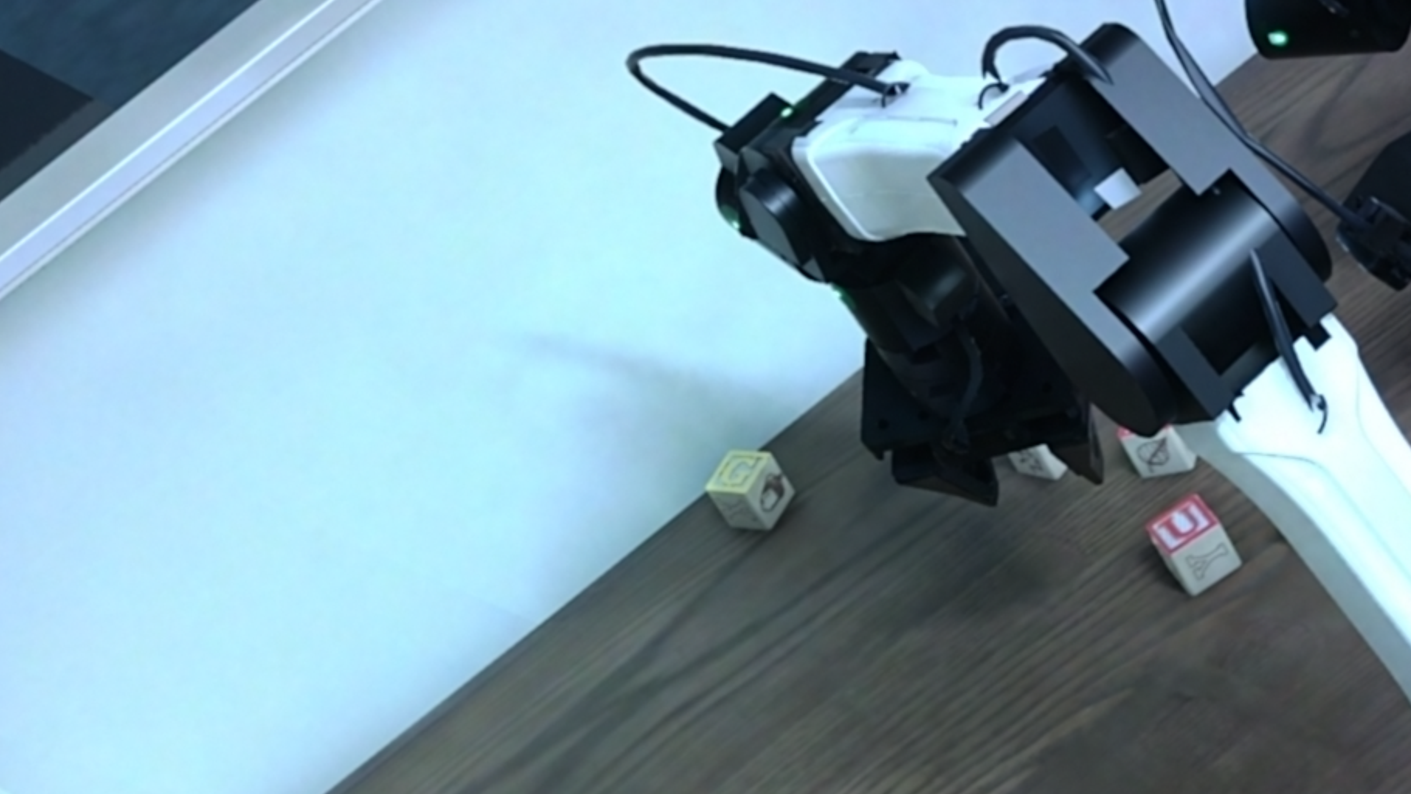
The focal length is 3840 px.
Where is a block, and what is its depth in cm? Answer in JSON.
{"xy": [740, 501], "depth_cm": 207.6}
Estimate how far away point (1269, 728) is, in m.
1.802
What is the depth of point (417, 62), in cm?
194.7
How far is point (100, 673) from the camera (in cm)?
201.5
